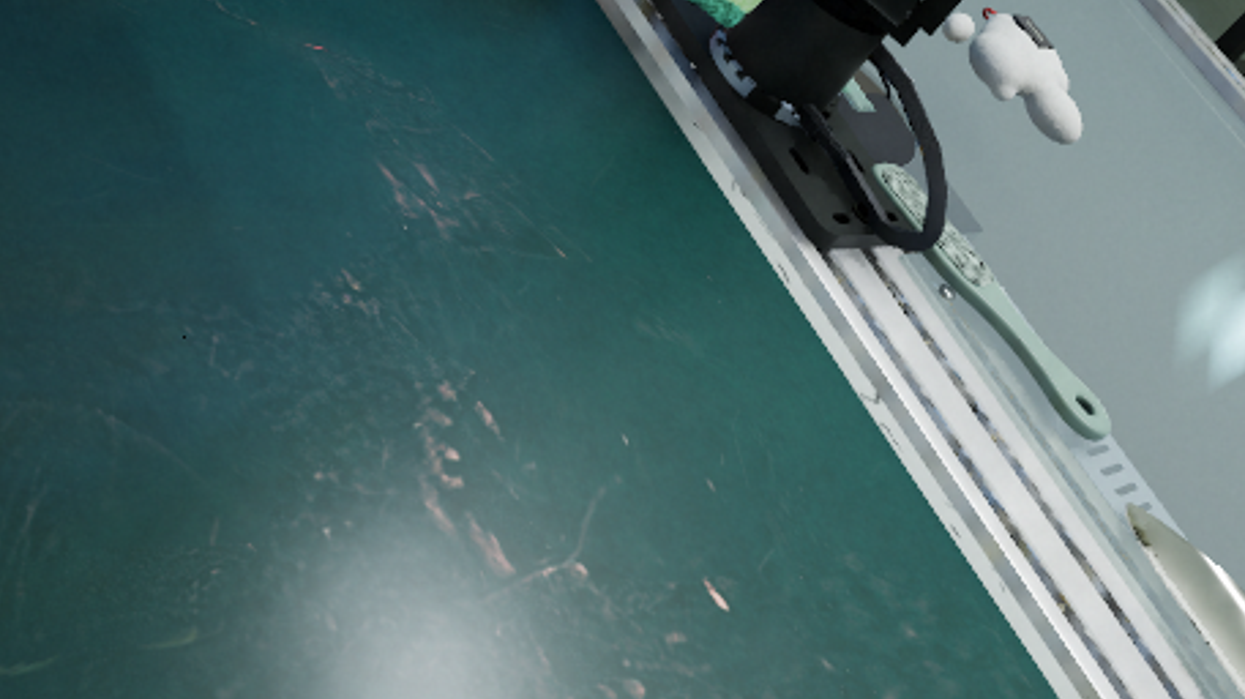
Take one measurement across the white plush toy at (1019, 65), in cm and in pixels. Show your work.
Physical size ≈ 9.0 cm
Opposite edges: (985, 24), (1078, 136)
Apparent size = sqrt((1078 - 985)^2 + (136 - 24)^2) = 146 px
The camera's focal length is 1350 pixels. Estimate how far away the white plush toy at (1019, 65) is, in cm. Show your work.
Distance = focal length * physical size / apparent size = 1350 * 9.0 / 146 = 83.2 cm
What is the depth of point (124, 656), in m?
0.318
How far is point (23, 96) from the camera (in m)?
0.407
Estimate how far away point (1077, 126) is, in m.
0.812
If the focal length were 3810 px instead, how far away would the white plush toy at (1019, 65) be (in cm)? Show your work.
Distance = focal length * physical size / apparent size = 3810 * 9.0 / 146 = 234.9 cm
